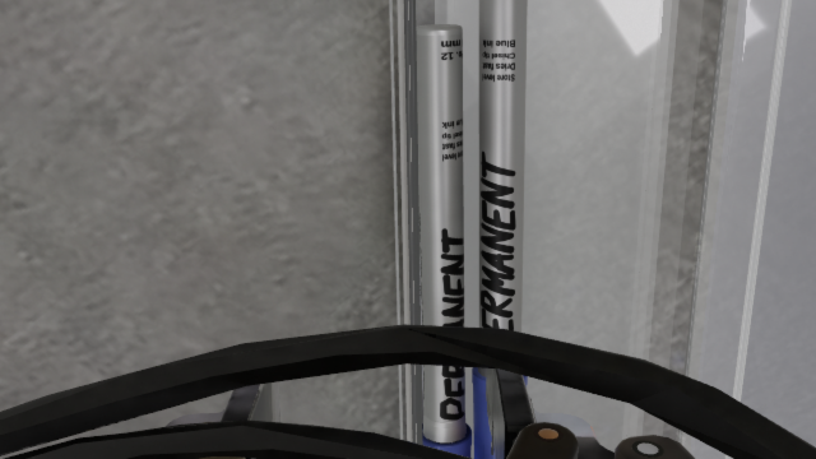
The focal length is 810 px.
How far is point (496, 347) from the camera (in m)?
0.092
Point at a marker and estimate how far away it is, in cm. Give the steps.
Pixel: (501, 154)
Endpoints: (479, 166), (524, 166)
Size in pixels = 524 - 479 = 45 px
Real size ≈ 1.2 cm
Distance = focal length · real size / size in pixels = 810 · 1.2 / 45 = 21.6 cm
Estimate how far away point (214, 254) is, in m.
0.252
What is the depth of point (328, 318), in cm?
26.3
